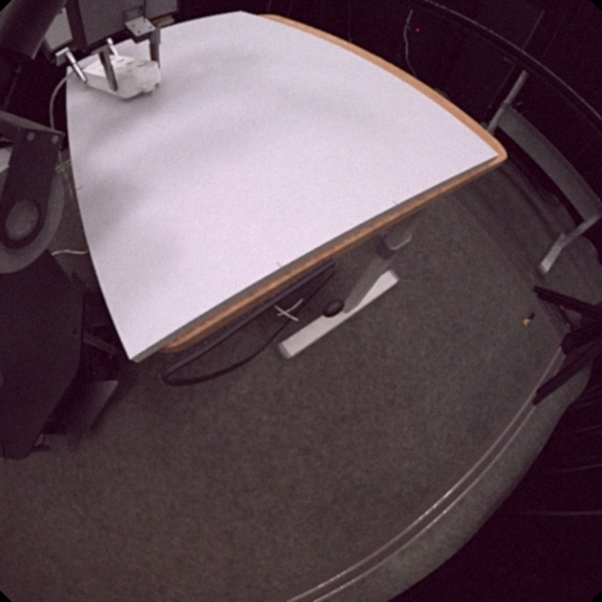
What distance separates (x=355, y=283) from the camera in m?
0.945

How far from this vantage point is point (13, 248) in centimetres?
11.5

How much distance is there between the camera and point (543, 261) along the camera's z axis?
3.526 ft

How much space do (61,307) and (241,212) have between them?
57.0cm

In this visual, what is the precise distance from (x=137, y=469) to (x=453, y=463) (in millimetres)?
984

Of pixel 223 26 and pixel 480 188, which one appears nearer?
pixel 223 26

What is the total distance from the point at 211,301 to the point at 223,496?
0.735 metres

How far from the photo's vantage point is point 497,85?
42.76 inches

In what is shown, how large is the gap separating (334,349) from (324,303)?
0.151 metres

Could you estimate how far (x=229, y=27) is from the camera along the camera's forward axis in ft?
1.437

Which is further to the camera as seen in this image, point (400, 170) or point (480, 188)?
point (480, 188)

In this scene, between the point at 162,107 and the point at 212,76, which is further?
the point at 212,76

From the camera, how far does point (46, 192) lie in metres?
0.124

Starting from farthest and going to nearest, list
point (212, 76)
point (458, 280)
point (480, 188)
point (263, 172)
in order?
point (480, 188) > point (458, 280) > point (212, 76) > point (263, 172)

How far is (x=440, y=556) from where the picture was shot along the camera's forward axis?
23.94 inches

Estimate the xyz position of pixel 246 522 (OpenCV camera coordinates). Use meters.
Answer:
(-0.153, 0.625, 0.634)

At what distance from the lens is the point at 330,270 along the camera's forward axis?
954 millimetres

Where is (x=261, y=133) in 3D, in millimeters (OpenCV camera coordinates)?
(-42, -178, 267)

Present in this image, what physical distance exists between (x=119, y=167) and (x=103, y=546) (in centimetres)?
106.3

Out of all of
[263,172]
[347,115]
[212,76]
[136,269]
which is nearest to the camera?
[136,269]

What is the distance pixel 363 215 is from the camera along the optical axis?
0.233 metres

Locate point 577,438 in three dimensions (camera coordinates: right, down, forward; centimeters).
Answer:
(98.6, 49.2, 60.0)

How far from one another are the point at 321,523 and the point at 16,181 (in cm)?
92.5
